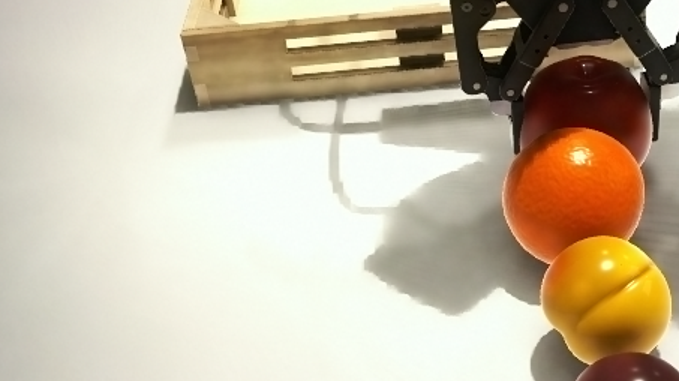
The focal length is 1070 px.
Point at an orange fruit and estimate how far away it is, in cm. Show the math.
Location: (598, 182)
Edges: (503, 211), (640, 171)
Size in the image = sqrt((640 - 503)^2 + (211 - 171)^2) = 143 px
Real size ≈ 7.1 cm
Depth = focal length * real size / size in the image = 1070 * 7.1 / 143 = 53.1 cm
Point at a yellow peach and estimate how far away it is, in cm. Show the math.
Location: (603, 309)
Edges: (562, 334), (654, 265)
Size in the image = sqrt((654 - 562)^2 + (334 - 265)^2) = 115 px
Real size ≈ 5.2 cm
Depth = focal length * real size / size in the image = 1070 * 5.2 / 115 = 48.4 cm
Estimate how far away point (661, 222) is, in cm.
58.7
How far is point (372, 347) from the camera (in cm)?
52.5
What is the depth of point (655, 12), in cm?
78.0
